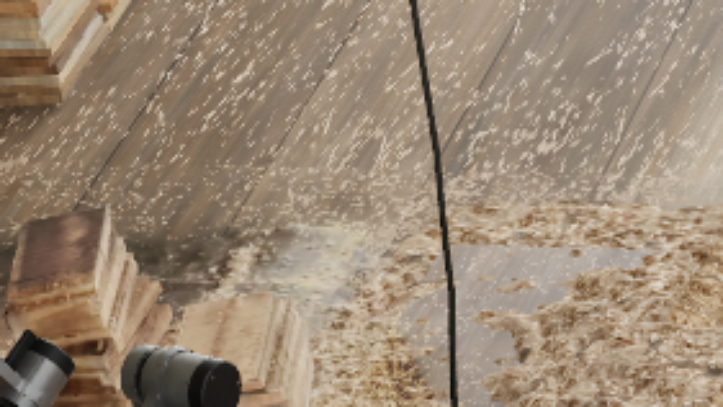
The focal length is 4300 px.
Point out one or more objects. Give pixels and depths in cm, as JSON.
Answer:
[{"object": "dark shingle", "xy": [57, 266], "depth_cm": 444.5}]

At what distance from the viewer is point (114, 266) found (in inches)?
177.09

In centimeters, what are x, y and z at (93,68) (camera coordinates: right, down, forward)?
(-32.7, -16.5, 526.3)

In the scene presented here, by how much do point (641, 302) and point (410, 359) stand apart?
251 millimetres

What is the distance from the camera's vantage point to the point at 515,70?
16.542 ft

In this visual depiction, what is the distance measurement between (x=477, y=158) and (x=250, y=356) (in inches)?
23.21

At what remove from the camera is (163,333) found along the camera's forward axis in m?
4.555

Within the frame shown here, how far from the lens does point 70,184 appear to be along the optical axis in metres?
5.031

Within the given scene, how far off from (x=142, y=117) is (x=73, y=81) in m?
0.141

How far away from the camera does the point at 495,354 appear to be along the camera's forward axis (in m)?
4.499

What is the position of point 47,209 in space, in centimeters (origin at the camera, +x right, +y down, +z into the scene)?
(-36.4, 0.7, 499.1)

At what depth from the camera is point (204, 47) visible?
5249 millimetres

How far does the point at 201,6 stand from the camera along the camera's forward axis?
5.343 meters

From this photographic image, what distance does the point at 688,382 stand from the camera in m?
4.340
